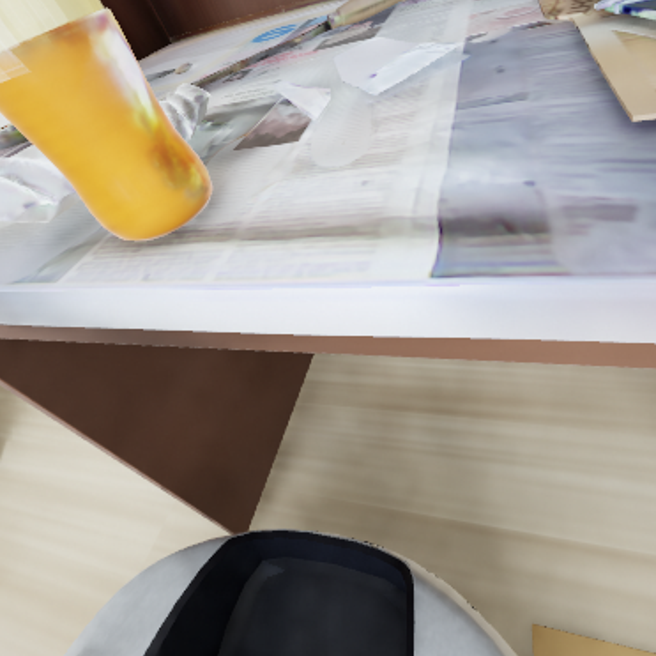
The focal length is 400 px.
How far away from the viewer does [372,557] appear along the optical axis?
624 millimetres

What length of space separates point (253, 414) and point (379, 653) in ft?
1.58

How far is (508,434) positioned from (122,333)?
796 mm

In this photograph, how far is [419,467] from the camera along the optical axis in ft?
3.06

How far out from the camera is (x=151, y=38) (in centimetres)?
64.9

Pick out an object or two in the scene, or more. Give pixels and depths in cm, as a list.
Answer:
- white paper sheet (405, 59): 24.5 cm
- wooden handled chisel (356, 13): 35.3 cm
- orange bottle (20, 30): 12.9 cm

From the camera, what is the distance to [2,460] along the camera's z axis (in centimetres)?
141.9

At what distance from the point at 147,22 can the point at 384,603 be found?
975 mm

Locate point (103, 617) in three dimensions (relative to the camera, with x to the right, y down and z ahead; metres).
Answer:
(-0.247, 0.302, 0.659)

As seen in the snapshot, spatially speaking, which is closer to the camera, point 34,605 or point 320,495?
point 320,495

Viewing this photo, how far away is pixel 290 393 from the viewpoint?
3.649 ft

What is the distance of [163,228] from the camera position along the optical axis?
19.8 cm

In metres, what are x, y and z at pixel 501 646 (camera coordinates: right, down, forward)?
(0.195, 0.295, 0.508)

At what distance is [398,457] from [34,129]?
908 millimetres

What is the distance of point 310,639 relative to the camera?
65.0 cm

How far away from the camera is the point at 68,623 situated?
1069mm
